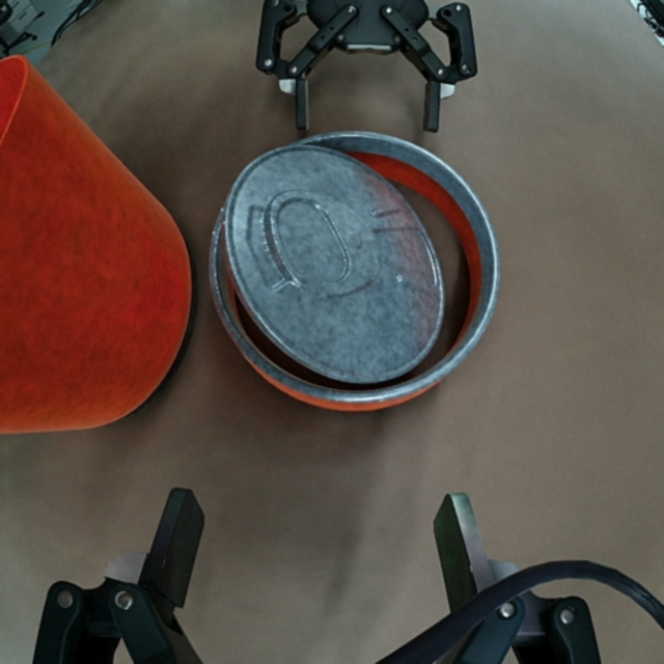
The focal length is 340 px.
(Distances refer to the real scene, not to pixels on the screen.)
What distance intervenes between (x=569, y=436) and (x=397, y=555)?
0.491ft

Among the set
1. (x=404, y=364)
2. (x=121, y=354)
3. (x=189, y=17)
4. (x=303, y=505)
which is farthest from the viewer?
(x=189, y=17)

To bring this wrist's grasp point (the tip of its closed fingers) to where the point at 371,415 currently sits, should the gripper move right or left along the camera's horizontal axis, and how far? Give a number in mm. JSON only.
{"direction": "right", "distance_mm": 31}

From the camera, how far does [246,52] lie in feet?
0.89

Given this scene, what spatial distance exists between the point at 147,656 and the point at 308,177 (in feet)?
0.68

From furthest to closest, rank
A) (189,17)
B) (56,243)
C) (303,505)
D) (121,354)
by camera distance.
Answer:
(189,17), (303,505), (121,354), (56,243)

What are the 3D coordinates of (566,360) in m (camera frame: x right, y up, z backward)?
(0.174, -0.021, -0.213)

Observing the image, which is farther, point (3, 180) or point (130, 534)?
point (130, 534)

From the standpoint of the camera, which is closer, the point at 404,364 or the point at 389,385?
the point at 404,364

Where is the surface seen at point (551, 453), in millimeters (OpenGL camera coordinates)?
(158, -88, -202)

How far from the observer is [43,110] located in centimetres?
7.3

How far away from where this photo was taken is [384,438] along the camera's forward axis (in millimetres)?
208

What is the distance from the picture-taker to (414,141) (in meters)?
0.24

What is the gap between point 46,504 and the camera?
0.20 m

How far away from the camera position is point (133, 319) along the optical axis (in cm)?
14.8

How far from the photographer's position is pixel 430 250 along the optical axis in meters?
0.22

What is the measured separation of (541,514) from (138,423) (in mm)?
299

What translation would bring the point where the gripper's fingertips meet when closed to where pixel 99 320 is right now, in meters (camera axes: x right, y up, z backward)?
(-0.093, 0.058, -0.009)

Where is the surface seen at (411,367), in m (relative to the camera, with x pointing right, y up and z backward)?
(0.042, -0.019, -0.180)

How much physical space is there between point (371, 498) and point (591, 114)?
44.5 centimetres

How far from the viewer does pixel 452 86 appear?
187mm

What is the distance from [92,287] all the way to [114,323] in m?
0.02

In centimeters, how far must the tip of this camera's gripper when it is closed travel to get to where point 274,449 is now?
10.1

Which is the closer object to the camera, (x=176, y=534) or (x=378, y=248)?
(x=176, y=534)

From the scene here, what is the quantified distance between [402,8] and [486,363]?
0.25 metres

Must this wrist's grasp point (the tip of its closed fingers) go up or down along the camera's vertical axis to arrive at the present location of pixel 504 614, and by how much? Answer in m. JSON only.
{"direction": "down", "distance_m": 0.018}

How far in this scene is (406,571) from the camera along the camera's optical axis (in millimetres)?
192
